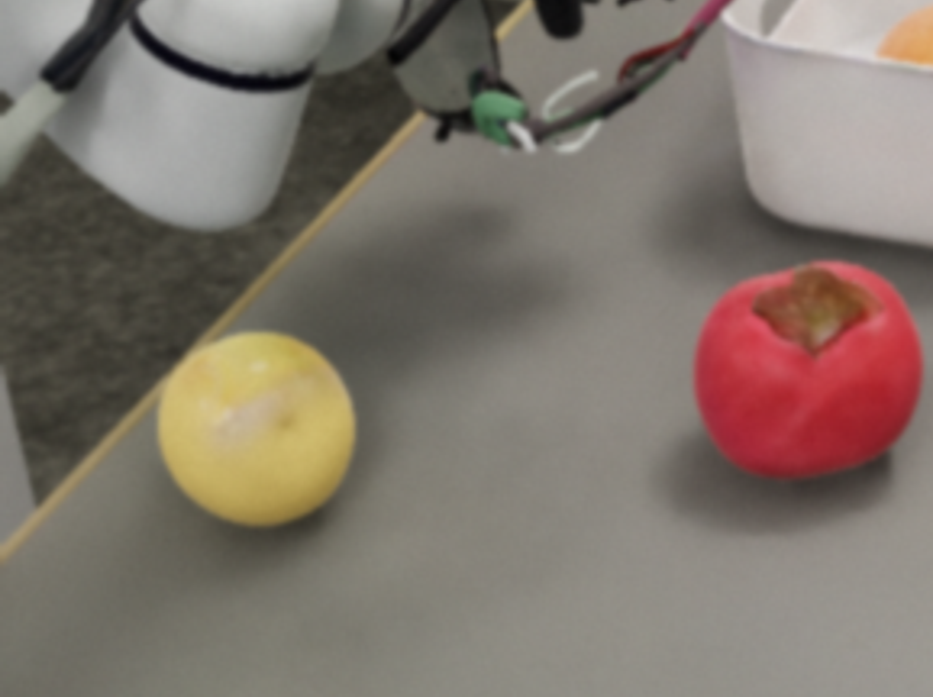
* **the yellow pear at column 269, row 463 grip opening (inches):** 2.6
* **viewer distance to the red tomato at column 782, row 379 (inches):** 36.6
* **gripper opening for the red tomato at column 782, row 379 (inches):** 3.3
* **the yellow pear at column 269, row 463 distance from lens (inches):** 35.9
